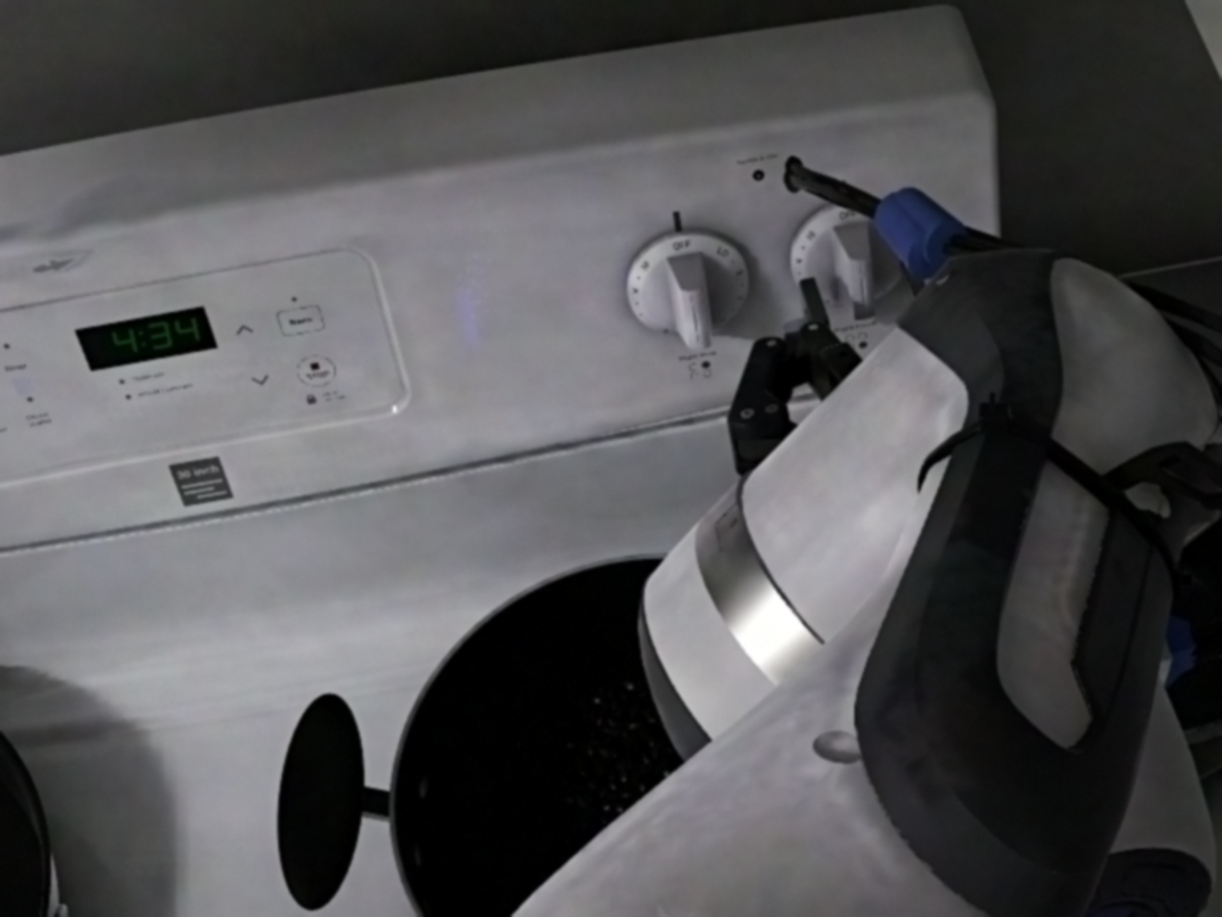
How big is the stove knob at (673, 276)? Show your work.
Physical size ≈ 5.3 cm
Edge pixels: (636, 257), (738, 310)
Size in the image = √((738 − 636)² + (310 − 257)²) = 115 px
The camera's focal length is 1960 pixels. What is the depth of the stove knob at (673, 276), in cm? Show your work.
Depth = focal length × physical size / size in the image = 1960 × 5.3 / 115 = 90.3 cm
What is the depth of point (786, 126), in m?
0.82
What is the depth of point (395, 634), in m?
1.01
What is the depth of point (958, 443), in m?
0.46
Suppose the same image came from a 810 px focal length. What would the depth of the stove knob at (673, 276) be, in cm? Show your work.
Depth = focal length × physical size / size in the image = 810 × 5.3 / 115 = 37.3 cm
